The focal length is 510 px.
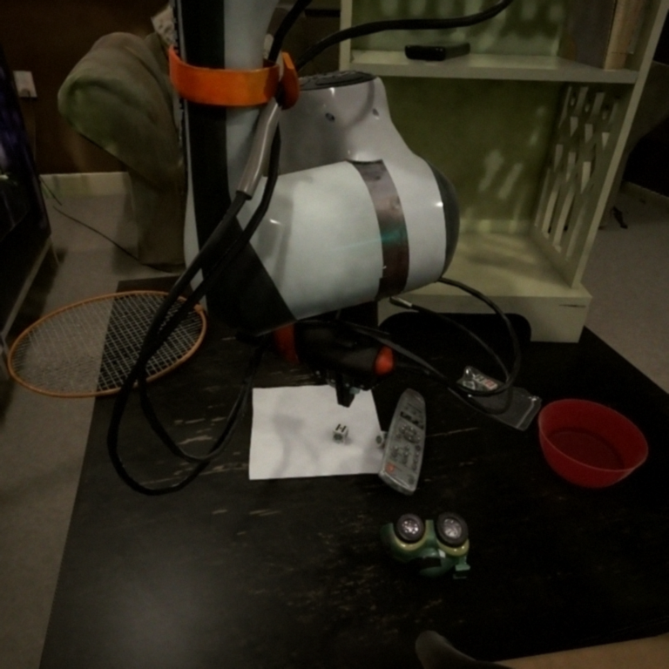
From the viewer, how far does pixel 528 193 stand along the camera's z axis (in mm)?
961

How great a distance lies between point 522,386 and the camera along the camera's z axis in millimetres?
742

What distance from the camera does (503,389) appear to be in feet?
1.311

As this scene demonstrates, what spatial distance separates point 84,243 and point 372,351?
1.992m

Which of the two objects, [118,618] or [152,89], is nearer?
[118,618]

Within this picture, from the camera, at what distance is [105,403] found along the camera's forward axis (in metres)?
0.689

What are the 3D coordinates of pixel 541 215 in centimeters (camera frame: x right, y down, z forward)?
(38.3, -22.0, 93.9)

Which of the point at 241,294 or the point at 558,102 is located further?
the point at 558,102

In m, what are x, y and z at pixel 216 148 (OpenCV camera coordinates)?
(-0.059, -0.093, 0.254)

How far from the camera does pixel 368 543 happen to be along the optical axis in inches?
20.53

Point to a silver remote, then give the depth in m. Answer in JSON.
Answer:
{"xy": [409, 454], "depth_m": 0.597}

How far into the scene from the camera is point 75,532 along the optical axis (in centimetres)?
52.3

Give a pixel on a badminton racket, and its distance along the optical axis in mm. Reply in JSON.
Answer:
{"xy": [104, 392], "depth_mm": 696}

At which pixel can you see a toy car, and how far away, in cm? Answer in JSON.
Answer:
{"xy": [449, 545], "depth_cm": 46.4}

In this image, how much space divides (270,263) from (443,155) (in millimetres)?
729

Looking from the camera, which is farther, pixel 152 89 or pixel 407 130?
pixel 152 89

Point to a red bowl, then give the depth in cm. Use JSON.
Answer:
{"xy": [575, 448], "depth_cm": 63.8}

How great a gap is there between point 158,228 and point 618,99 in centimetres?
145.7

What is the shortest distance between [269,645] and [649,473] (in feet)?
1.568

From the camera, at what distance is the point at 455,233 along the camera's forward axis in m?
0.329

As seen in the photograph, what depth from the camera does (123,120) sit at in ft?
5.089
